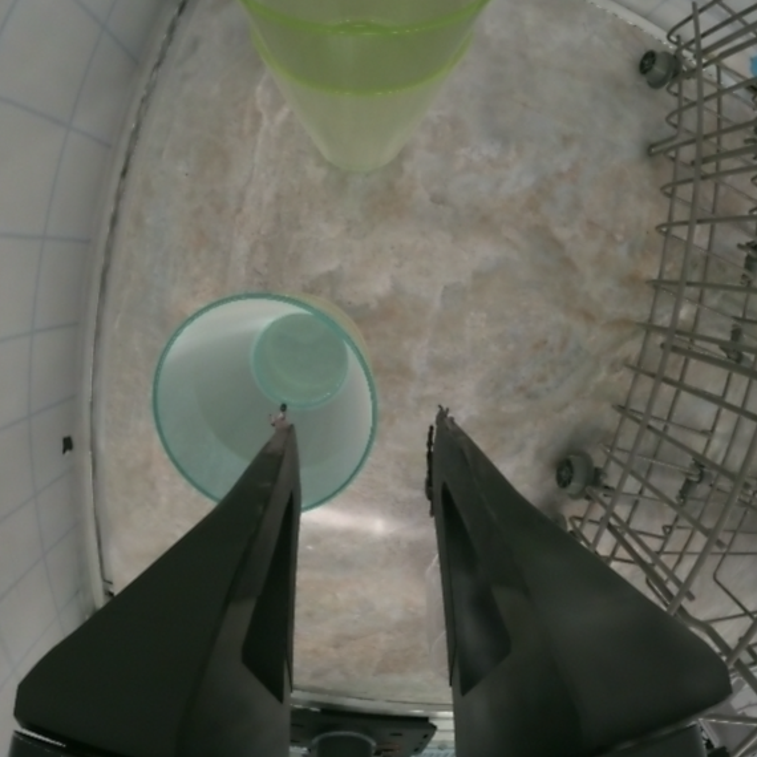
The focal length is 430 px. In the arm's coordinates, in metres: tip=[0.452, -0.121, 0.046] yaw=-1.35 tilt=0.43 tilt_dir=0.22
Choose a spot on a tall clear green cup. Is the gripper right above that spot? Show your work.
Tall clear green cup: at (376, 124)
Spot straight below the gripper: (362, 375)
Gap right in the image ≈ 0.006 m
Gap up in the image ≈ 0.106 m
Image right, in the arm's axes = (cos(yaw), sin(yaw)) = (cos(-1.35), sin(-1.35)) = (0.219, -0.976)
Image up, in the arm's axes = (-sin(yaw), cos(yaw)) = (0.976, 0.219)
Move = gap right * image right + gap up * image up = 0.006 * (0.219, -0.976) + 0.106 * (0.976, 0.219) = (0.105, 0.017) m
New position = tip + move = (0.452, -0.121) + (0.105, 0.017) = (0.557, -0.104) m
Length of the move = sqrt(0.105^2 + 0.017^2) = 0.106 m
Lined up (within 0.02 m)? 0.106 >= 0.02, so no
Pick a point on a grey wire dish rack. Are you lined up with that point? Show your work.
Grey wire dish rack: at (579, 484)
Spot straight below the gripper: (362, 375)
Gap right in the image ≈ 0.153 m
Gap up in the image ≈ -0.093 m
Image right, in the arm's axes = (cos(yaw), sin(yaw)) = (cos(-1.35), sin(-1.35)) = (0.219, -0.976)
Image up, in the arm's axes = (-sin(yaw), cos(yaw)) = (0.976, 0.219)
Move = gap right * image right + gap up * image up = 0.153 * (0.219, -0.976) + (-0.093) * (0.976, 0.219) = (-0.057, -0.170) m
New position = tip + move = (0.452, -0.121) + (-0.057, -0.170) = (0.395, -0.291) m
Length of the move = sqrt((-0.057)^2 + (-0.170)^2) = 0.179 m
Lined up (within 0.02 m)? 0.179 >= 0.02, so no
